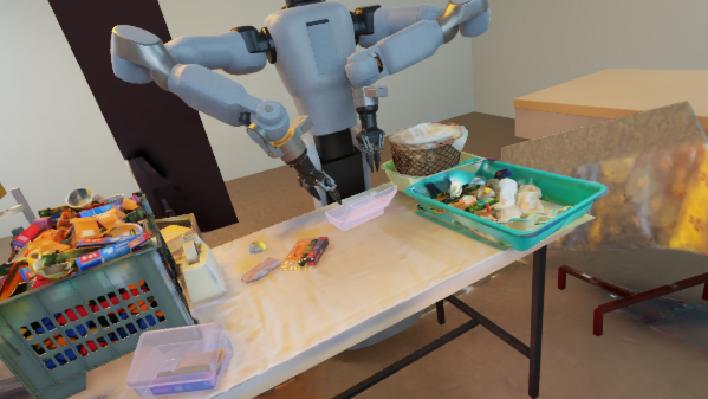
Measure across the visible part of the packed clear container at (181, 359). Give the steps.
Real size ≈ 12.0 cm
Edge pixels: (175, 328), (182, 394)
Size in pixels = √((182 - 175)² + (394 - 328)²) = 66 px
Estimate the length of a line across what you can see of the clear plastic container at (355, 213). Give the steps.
Real size ≈ 21.4 cm
Edge pixels: (330, 223), (393, 196)
Size in pixels = √((393 - 330)² + (223 - 196)²) = 69 px
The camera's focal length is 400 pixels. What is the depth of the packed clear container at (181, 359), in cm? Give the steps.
Distance = focal length × real size / size in pixels = 400 × 12.0 / 66 = 72.7 cm
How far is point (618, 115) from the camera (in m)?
1.362
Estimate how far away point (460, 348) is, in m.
1.659
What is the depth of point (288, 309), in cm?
89.9
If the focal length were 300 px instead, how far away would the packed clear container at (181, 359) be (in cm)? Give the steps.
Distance = focal length × real size / size in pixels = 300 × 12.0 / 66 = 54.5 cm
